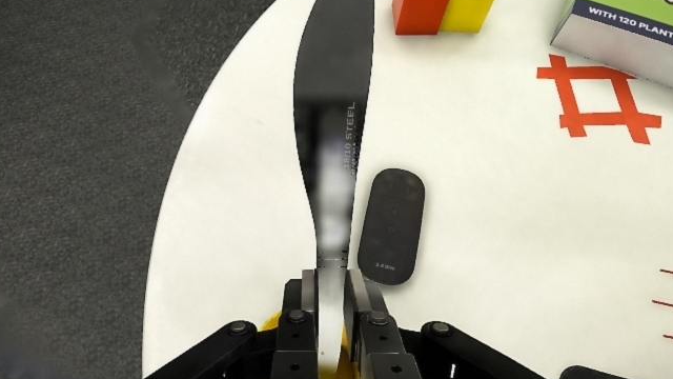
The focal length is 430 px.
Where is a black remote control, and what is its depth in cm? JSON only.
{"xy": [385, 238], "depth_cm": 39.6}
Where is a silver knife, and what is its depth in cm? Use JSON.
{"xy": [331, 159], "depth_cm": 13.5}
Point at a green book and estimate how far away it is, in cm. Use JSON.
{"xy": [669, 26], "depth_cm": 44.8}
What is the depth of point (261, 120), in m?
0.45
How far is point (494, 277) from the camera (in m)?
0.39
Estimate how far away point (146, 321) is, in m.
0.37
